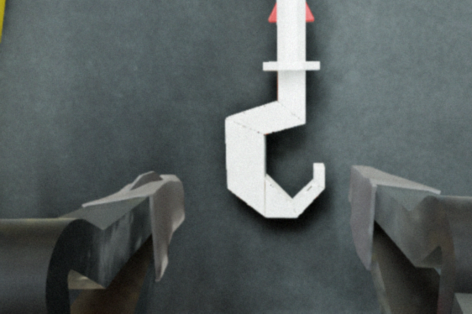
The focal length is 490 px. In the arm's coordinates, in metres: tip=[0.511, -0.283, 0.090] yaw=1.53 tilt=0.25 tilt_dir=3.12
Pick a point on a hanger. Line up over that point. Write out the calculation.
Hanger: pixel (246, 124)
Where the gripper would land: (267, 175)
Error right in the image: about -0.008 m
Error up in the image: about 0.020 m
Image right, in the arm's axes = (cos(yaw), sin(yaw)) = (cos(1.53), sin(1.53)) = (0.041, 0.999)
Image up, in the arm's axes = (-sin(yaw), cos(yaw)) = (-0.999, 0.041)
Move = error right * image right + error up * image up = -0.008 * (0.041, 0.999) + 0.020 * (-0.999, 0.041) = (-0.020, -0.007) m
Goal = tip + move = (0.511, -0.283) + (-0.020, -0.007) = (0.491, -0.290) m
Distance to move = sqrt((-0.020)^2 + (-0.007)^2) = 0.021 m
Lined up before moving (within 0.02 m)? 0.021 >= 0.02, so no
